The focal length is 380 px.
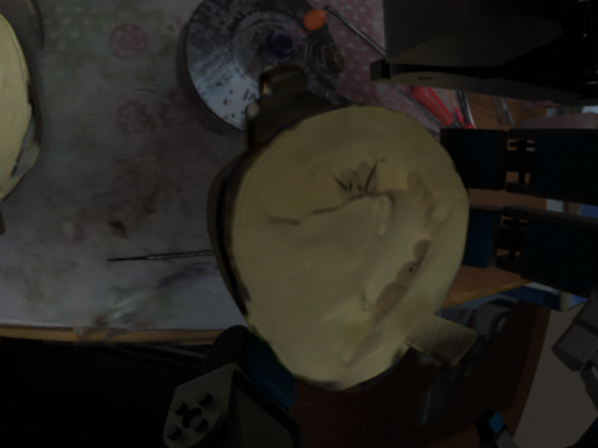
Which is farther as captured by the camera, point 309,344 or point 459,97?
point 459,97

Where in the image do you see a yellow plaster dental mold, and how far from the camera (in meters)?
[314,194], 0.112 meters

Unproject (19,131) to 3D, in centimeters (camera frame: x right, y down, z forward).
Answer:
(-12.5, -3.8, 13.3)

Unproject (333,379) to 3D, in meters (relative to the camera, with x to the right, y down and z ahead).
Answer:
(0.012, 0.053, 0.121)

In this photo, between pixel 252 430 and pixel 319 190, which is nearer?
pixel 252 430

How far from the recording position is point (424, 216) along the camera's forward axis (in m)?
0.135

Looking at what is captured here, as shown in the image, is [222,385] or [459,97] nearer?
[222,385]

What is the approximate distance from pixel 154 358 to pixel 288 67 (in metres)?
0.625

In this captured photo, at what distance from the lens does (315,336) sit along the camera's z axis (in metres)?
0.116

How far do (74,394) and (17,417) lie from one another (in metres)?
0.131

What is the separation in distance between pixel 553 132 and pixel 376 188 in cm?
7.2

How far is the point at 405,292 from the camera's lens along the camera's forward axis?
0.438 ft

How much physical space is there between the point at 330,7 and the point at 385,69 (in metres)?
0.193

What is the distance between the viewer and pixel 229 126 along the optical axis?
18.8 cm

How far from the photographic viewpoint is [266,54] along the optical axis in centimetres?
17.5

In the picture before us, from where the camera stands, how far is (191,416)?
83 mm

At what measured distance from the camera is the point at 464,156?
0.459 feet

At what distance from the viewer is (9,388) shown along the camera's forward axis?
0.462m
